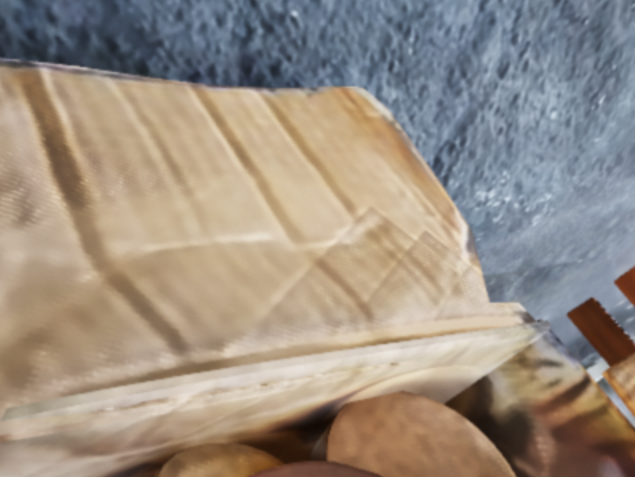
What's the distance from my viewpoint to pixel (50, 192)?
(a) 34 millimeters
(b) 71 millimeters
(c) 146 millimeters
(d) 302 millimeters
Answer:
c
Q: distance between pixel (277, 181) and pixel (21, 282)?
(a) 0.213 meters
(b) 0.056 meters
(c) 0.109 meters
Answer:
c
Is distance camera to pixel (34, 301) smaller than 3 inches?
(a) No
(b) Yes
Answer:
a
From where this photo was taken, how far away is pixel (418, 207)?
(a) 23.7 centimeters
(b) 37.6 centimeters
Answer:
a
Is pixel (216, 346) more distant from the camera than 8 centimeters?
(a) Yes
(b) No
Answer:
a
